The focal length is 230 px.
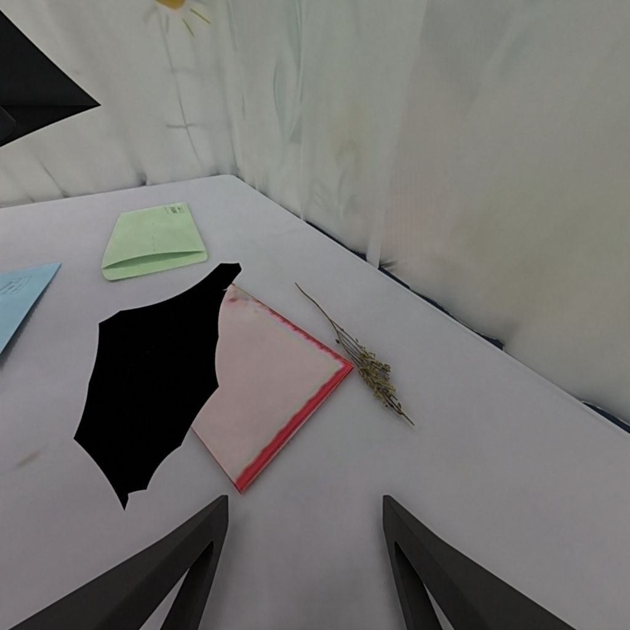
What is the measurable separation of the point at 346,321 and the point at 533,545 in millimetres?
164

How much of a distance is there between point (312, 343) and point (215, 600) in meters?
0.14

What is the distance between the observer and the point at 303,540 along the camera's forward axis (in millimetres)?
110

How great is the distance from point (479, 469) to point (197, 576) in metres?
0.14

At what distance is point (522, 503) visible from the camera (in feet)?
0.39

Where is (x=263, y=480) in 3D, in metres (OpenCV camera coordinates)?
(-0.028, 0.091, 0.127)

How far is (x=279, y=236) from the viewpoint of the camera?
342 millimetres

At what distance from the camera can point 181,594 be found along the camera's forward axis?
7.5 cm

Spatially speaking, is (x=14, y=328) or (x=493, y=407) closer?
(x=493, y=407)

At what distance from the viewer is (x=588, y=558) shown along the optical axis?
10.5 centimetres

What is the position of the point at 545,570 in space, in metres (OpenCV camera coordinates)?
(0.102, 0.113, 0.103)

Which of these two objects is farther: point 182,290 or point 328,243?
point 328,243

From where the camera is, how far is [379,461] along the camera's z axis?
133 mm

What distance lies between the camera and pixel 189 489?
0.12m

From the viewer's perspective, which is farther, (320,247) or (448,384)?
(320,247)

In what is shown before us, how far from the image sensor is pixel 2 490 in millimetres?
125

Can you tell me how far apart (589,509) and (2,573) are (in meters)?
0.28
